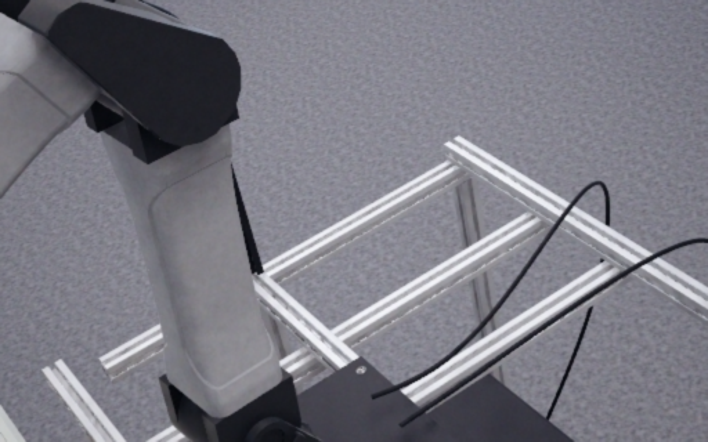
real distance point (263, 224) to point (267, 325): 1.11 metres
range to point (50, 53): 0.64 metres
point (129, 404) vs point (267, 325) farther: point (129, 404)
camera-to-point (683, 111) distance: 2.39 metres
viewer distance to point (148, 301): 2.24 metres
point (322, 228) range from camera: 2.31 metres
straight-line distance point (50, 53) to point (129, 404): 1.46 metres
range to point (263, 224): 2.35 metres
